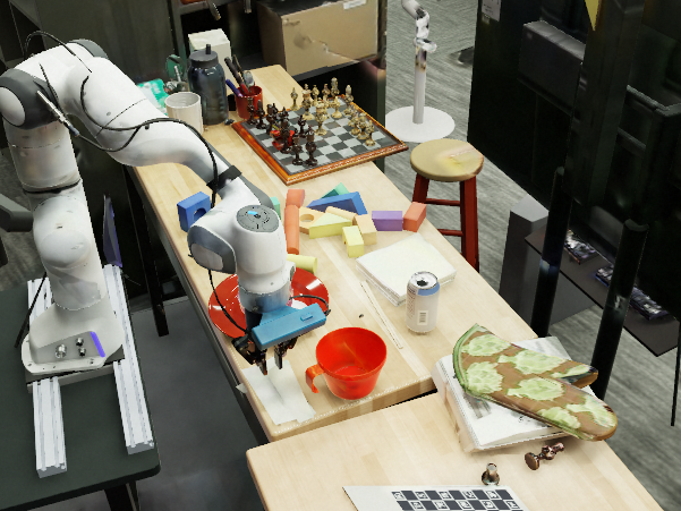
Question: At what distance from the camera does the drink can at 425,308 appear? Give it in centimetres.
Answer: 163 cm

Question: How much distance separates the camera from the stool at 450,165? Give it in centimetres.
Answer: 266 cm

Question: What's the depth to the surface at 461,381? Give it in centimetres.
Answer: 148 cm

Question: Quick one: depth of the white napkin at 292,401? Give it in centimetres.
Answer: 152 cm

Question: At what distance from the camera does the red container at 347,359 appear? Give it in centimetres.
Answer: 160 cm

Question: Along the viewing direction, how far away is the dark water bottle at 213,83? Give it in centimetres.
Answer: 234 cm

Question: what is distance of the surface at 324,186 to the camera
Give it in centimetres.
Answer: 214 cm

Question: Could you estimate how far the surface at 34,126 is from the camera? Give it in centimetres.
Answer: 136 cm

